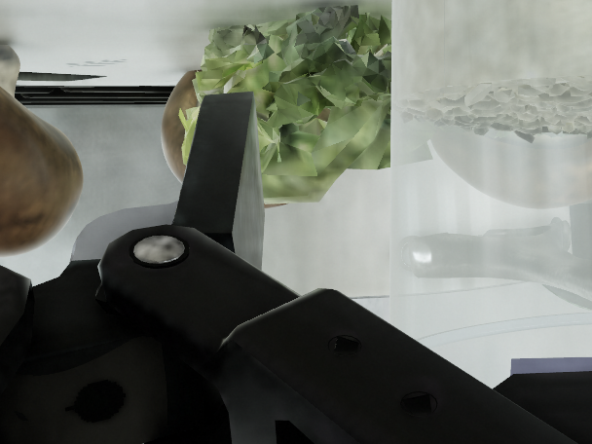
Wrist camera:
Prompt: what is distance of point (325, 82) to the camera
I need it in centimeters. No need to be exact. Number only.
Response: 21

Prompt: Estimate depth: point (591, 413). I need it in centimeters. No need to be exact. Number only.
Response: 9

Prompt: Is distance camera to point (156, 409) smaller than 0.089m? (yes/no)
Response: No

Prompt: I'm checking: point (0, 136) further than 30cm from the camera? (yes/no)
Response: No

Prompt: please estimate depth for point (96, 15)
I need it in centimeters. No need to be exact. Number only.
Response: 22

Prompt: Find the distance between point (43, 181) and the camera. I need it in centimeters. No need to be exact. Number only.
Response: 24

